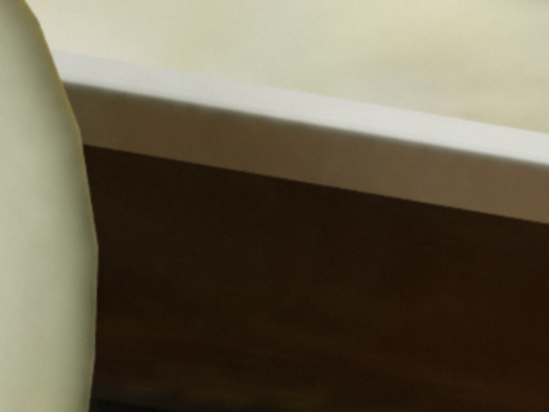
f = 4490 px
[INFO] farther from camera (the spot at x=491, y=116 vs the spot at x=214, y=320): spot at x=214, y=320
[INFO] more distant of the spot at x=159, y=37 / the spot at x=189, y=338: spot at x=189, y=338
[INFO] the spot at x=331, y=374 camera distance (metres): 1.28
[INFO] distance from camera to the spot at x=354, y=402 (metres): 1.32
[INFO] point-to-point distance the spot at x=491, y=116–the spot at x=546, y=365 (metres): 0.43
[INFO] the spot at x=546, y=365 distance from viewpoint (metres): 1.21
